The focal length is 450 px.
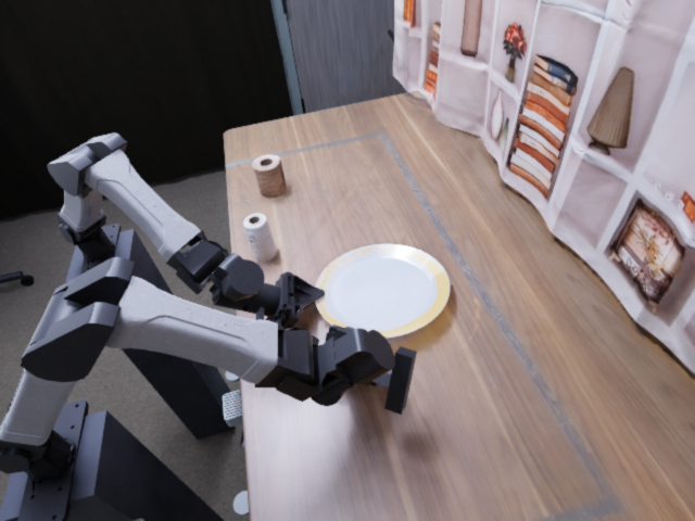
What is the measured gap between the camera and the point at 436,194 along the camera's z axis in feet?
3.549

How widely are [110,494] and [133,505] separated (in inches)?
3.18

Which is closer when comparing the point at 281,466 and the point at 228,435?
the point at 281,466

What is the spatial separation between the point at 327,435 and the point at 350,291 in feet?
0.939

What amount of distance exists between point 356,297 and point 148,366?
2.462 ft

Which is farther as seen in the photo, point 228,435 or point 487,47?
point 228,435

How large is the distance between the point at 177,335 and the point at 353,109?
1.126 metres

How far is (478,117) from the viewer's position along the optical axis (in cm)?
119.3

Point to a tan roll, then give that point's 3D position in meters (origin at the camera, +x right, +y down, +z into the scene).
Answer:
(272, 179), at (-0.187, -0.200, 1.102)

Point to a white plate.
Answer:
[404, 291]

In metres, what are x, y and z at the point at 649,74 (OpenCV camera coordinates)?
(0.436, -0.268, 0.642)

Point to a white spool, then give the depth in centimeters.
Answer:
[254,233], 91.8 centimeters

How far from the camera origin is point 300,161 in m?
1.249

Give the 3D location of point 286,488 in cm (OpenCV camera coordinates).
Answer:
(-8.9, 33.1, 64.5)

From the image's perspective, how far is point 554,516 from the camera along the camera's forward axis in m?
0.587

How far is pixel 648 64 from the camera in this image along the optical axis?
2.093 ft

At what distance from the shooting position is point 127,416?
1716 mm

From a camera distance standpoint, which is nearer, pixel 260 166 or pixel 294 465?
pixel 294 465

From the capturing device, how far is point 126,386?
1.808 metres

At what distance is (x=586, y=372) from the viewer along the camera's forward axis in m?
0.721
